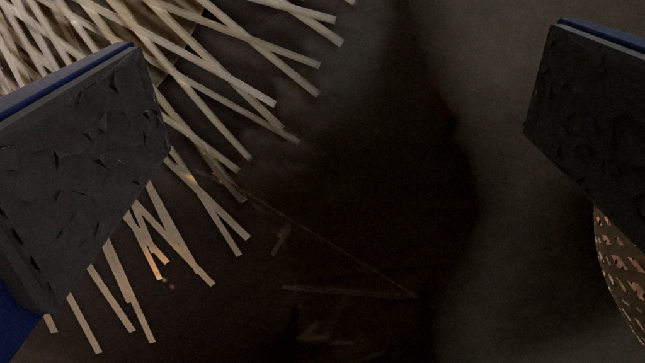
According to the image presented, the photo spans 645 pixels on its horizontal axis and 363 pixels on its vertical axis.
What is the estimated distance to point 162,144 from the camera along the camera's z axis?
90 mm

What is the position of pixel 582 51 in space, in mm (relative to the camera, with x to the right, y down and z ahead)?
(47, -24, 69)

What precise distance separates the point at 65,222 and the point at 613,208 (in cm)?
8.7

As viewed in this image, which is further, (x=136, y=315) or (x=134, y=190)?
(x=136, y=315)

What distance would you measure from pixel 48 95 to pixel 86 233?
2.2 centimetres

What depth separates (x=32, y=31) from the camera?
0.245 m

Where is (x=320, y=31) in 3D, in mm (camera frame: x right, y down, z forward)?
(-1, -96, 244)

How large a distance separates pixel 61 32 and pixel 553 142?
29.1 centimetres

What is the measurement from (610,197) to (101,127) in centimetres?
8.7

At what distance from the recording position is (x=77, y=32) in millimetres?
249

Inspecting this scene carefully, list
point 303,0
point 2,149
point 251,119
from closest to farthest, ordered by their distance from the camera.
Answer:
point 2,149, point 303,0, point 251,119

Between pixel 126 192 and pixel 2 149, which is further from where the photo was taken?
pixel 126 192

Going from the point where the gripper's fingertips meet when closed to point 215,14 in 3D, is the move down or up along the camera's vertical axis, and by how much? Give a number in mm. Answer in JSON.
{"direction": "up", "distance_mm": 86}

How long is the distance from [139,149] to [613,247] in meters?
0.228

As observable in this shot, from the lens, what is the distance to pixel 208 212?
0.290m

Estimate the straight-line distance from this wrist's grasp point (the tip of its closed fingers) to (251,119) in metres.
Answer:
0.182

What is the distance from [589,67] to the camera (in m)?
0.068

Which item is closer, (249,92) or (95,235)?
(95,235)

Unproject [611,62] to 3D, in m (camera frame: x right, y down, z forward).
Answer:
(0.047, -0.019, 0.062)

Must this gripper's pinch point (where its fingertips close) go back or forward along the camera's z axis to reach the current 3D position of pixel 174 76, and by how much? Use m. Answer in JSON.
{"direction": "forward", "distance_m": 0.165}

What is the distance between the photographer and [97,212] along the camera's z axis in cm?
6.4

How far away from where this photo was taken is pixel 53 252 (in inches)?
2.12

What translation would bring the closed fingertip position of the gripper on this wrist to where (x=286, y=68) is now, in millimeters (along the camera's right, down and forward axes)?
(-28, -54, 163)

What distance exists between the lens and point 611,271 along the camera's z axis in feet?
0.674

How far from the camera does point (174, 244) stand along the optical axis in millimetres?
300

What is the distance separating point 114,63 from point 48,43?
0.787 feet

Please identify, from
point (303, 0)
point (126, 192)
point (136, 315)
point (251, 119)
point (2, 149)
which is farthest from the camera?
point (136, 315)
